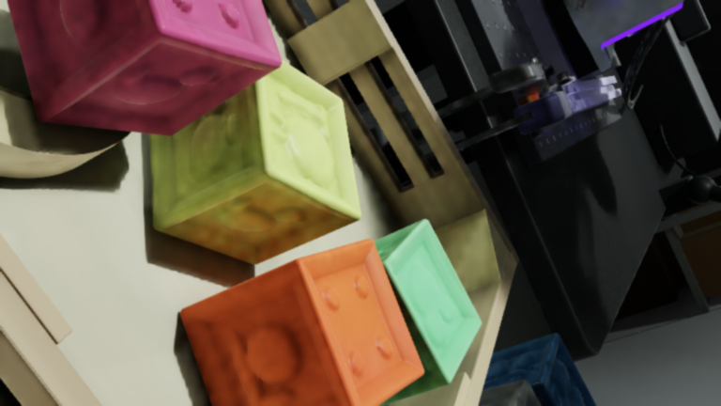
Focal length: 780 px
Looking at the orange block seen at (299,357) and the spot at (322,132), the camera sits closer to the orange block seen at (299,357).
In this image, the depth of the spot at (247,144) is roughly 26 cm.
From the viewpoint of this photo, the spot at (136,140) is 28 cm away.
